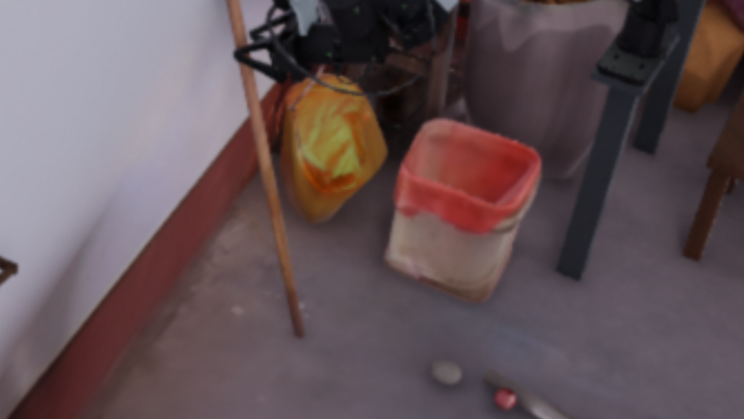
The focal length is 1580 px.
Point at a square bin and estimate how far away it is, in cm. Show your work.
Position in the image: (453, 199)
Edges: (425, 286), (487, 131)
Apparent size = √((487 − 425)² + (286 − 131)²) = 167 px
Real size ≈ 27.2 cm
Depth = focal length × real size / apparent size = 1580 × 27.2 / 167 = 257.3 cm
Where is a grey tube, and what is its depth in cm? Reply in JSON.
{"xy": [531, 400], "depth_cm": 228.5}
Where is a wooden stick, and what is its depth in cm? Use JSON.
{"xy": [279, 219], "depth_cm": 228.3}
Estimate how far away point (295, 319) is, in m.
2.354
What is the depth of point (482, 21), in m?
2.705
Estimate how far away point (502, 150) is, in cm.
256.0
